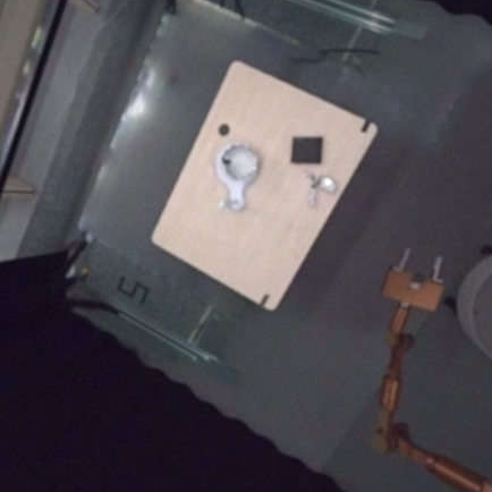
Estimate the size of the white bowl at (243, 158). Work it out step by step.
Actual size: about 15.0 cm
Edge pixels: (238, 143), (238, 181)
Apparent size = 181 - 143 = 38 px
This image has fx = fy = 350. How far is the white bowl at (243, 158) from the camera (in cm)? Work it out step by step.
Depth = focal length * actual size / apparent size = 350 * 15.0 / 38 = 138.2 cm
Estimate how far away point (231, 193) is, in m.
1.375
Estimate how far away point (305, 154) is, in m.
1.292
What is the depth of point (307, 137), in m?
1.284
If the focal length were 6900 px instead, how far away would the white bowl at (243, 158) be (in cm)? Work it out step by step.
Depth = focal length * actual size / apparent size = 6900 * 15.0 / 38 = 2723.7 cm
